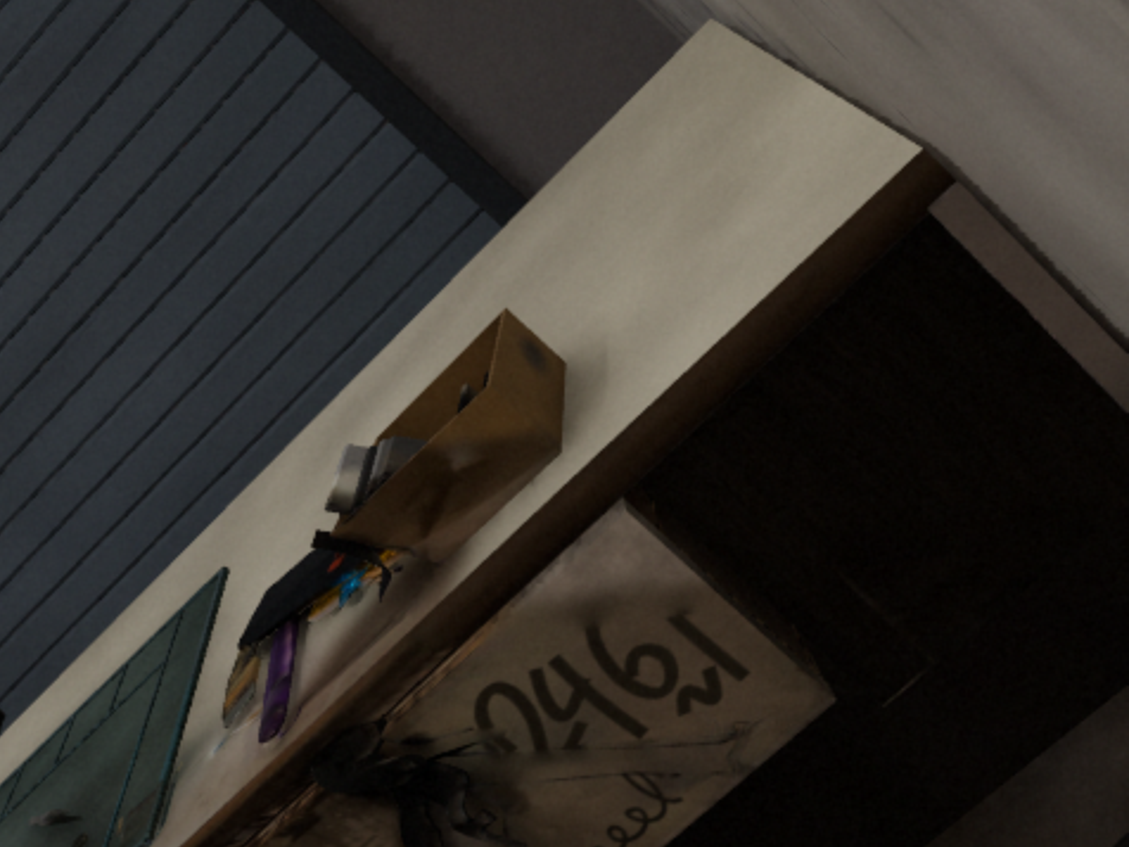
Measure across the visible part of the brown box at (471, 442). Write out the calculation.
Physical size: about 16.7 cm
Endpoints: (359, 557), (557, 355)
Size in the image = sqrt((557 - 359)^2 + (557 - 355)^2) = 283 px
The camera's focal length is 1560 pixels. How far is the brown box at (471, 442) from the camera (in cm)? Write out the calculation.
Distance = focal length * physical size / size in the image = 1560 * 16.7 / 283 = 92.1 cm
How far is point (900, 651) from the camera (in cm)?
82.1
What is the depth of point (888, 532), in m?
0.80
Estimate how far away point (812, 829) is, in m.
1.47
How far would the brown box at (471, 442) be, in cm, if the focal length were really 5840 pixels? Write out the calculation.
Distance = focal length * physical size / size in the image = 5840 * 16.7 / 283 = 344.6 cm
